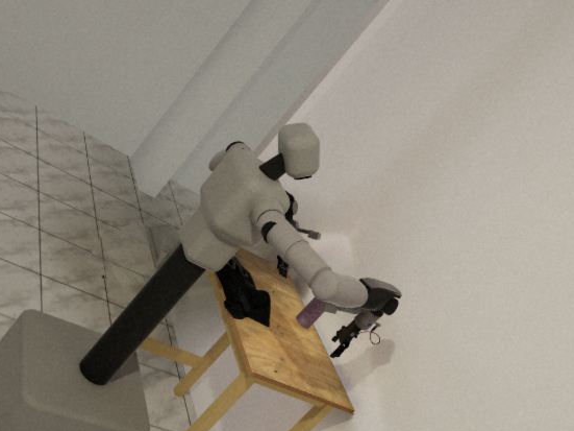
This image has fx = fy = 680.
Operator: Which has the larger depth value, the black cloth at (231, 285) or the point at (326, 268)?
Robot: black cloth at (231, 285)
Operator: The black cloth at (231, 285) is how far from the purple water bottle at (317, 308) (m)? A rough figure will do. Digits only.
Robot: 0.4
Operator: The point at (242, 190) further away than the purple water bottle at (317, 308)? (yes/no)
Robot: no
